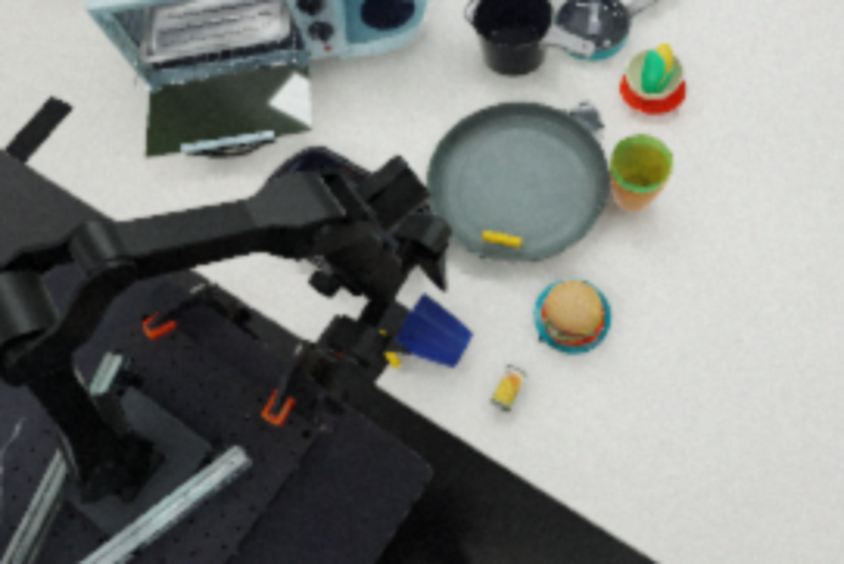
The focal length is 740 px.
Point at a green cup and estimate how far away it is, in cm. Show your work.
Pixel: (633, 166)
Edges: (611, 163), (672, 163)
Apparent size = 672 - 611 = 61 px
Actual size ~ 7.9 cm
Distance = focal length * actual size / apparent size = 740 * 7.9 / 61 = 95.8 cm
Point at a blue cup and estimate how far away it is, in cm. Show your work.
Pixel: (443, 334)
Edges: (408, 317), (463, 349)
Apparent size = sqrt((463 - 408)**2 + (349 - 317)**2) = 64 px
Actual size ~ 7.8 cm
Distance = focal length * actual size / apparent size = 740 * 7.8 / 64 = 90.2 cm
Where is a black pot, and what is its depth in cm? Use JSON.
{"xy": [509, 38], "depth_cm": 115.8}
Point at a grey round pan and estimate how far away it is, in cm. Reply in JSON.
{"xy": [521, 179], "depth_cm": 104.7}
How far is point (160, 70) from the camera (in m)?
1.134
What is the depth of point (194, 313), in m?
0.999
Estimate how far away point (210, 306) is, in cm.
100.5
